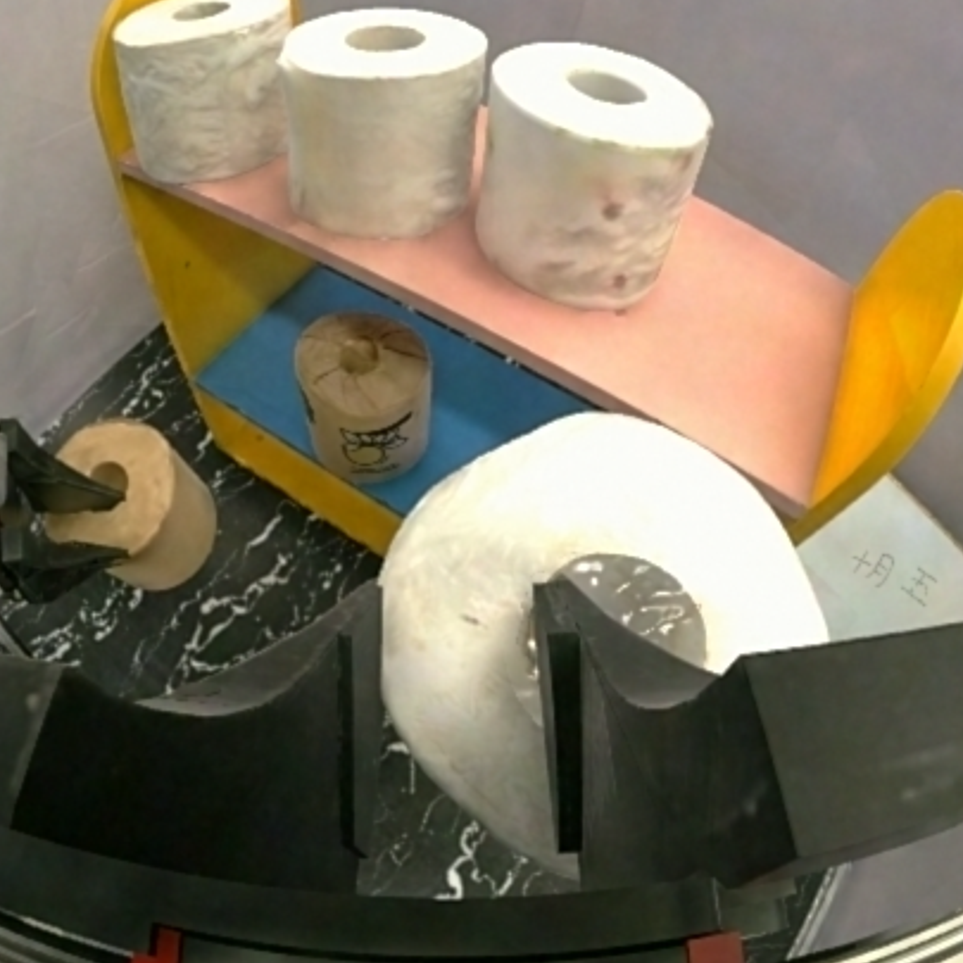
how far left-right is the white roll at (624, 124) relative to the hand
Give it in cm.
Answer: 6.7 centimeters to the right
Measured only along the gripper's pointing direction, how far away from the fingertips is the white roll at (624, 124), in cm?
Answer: ~18.6 centimeters
